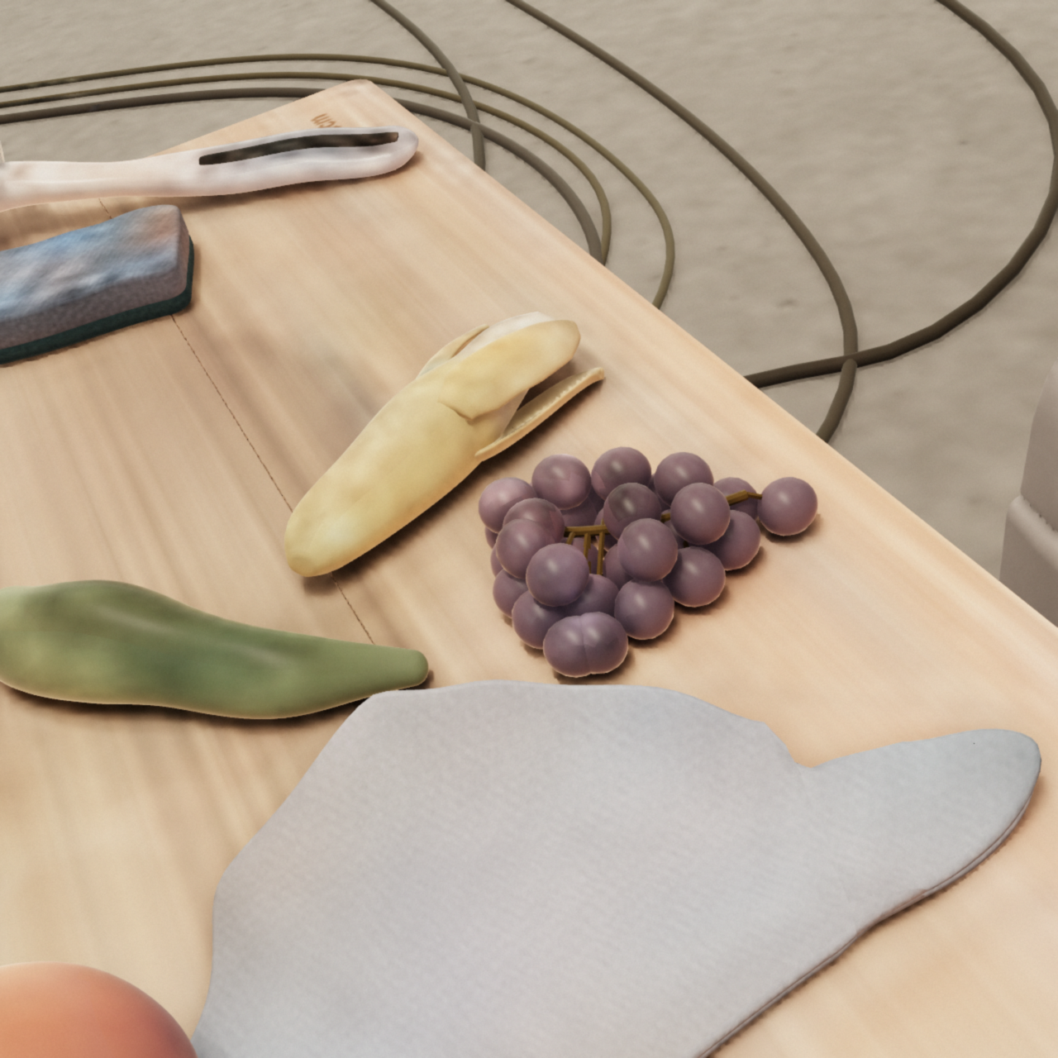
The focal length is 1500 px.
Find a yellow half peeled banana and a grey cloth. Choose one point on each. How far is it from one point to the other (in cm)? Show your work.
Yellow half peeled banana: pixel (489, 380), depth ≈ 46.7 cm
Grey cloth: pixel (625, 807), depth ≈ 34.9 cm
Offset across the image ≈ 11.7 cm
Depth offset = 46.7 - 34.9 = 11.8 cm
Total distance = √(offset across the image² + depth offset²) = √(11.7² + 11.8²) = 16.6 cm
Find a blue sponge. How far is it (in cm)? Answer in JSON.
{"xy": [135, 272], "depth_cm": 59.5}
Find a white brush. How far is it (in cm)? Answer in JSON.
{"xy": [226, 161], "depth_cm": 67.0}
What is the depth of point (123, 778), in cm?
40.3
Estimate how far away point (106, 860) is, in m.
0.38
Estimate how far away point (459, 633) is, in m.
0.42
